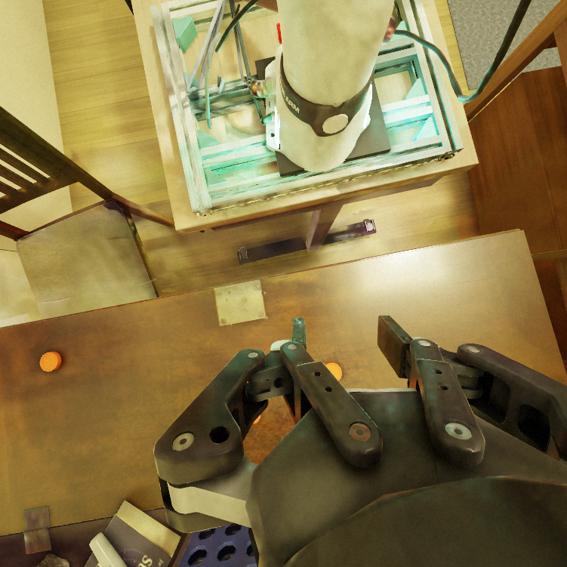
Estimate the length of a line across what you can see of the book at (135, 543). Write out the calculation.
Real span: about 10.5 cm
Edges: (108, 525), (168, 564)
Span in the image = sqrt((168 - 108)^2 + (564 - 525)^2) = 72 px
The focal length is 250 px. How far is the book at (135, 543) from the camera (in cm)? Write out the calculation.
Distance from the camera = focal length * real span / span in the image = 250 * 10.5 / 72 = 36.5 cm
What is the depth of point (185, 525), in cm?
7.0
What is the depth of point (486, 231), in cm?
117.2
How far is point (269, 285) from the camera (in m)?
0.426
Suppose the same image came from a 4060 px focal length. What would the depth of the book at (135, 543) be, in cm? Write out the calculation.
Distance from the camera = focal length * real span / span in the image = 4060 * 10.5 / 72 = 592.1 cm
